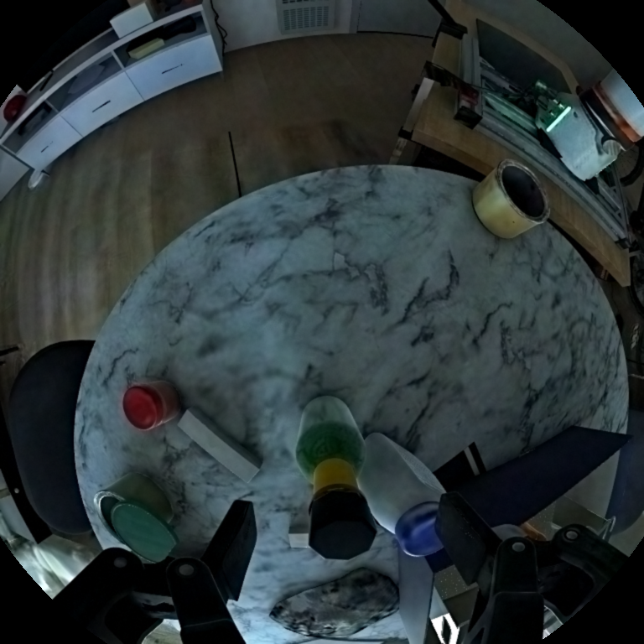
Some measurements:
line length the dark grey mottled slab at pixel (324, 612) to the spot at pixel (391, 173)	573 mm.
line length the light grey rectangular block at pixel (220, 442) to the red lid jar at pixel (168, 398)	68 mm.
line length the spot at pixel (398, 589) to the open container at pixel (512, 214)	511 mm.
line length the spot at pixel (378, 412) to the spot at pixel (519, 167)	332 mm.
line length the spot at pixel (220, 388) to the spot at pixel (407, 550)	221 mm.
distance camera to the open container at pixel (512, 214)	222 mm.
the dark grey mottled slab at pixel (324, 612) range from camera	202 mm.
